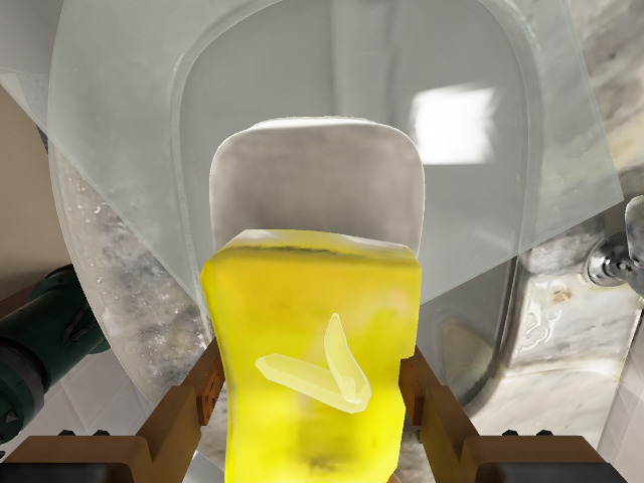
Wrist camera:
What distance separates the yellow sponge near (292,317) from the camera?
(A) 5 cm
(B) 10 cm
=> (B)
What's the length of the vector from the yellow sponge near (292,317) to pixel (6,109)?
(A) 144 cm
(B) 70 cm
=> (A)
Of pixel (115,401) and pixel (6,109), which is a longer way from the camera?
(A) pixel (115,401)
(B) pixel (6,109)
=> (A)
